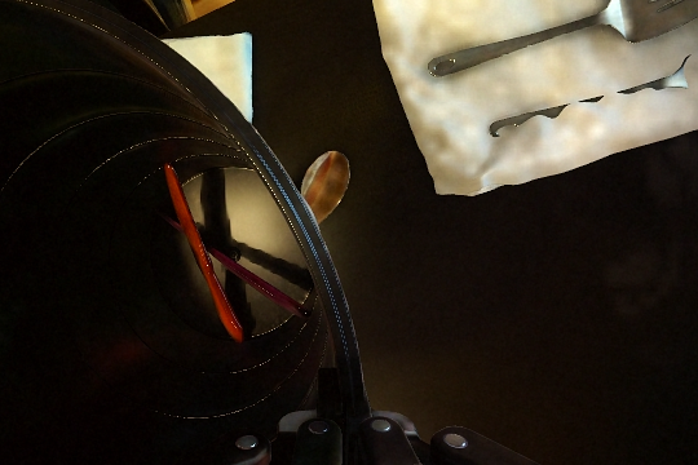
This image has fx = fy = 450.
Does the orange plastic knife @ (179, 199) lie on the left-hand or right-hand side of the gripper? left
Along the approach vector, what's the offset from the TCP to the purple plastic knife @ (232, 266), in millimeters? 221 millimeters
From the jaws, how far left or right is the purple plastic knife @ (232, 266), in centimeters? left: 7.5 centimeters
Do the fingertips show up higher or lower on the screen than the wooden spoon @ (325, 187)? lower
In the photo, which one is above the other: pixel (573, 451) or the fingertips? the fingertips
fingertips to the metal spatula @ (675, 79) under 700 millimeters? yes
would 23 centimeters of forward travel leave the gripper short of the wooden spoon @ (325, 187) yes
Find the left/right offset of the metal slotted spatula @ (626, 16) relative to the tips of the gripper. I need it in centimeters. right: 27.4 centimeters
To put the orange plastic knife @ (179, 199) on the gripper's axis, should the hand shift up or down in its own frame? up
